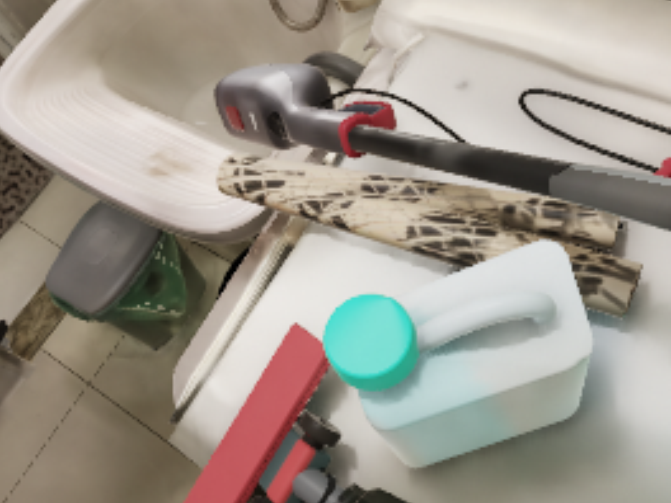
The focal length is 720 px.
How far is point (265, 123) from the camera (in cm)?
84.2
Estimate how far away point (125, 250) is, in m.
1.60
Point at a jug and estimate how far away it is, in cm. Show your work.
Pixel: (517, 349)
Endpoints: (358, 394), (586, 318)
Apparent size = √((586 − 358)² + (394 − 318)²) = 240 px
True size ≈ 15.9 cm
Depth = focal length × true size / apparent size = 720 × 15.9 / 240 = 47.7 cm
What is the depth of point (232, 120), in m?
0.92
